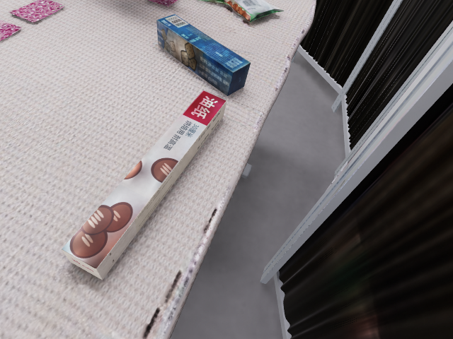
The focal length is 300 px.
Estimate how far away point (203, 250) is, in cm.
36.1
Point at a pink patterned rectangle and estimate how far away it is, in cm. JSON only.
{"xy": [26, 13], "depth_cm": 58.2}
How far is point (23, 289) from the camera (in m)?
0.303
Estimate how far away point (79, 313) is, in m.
0.299
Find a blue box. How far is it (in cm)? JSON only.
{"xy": [178, 31], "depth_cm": 54.1}
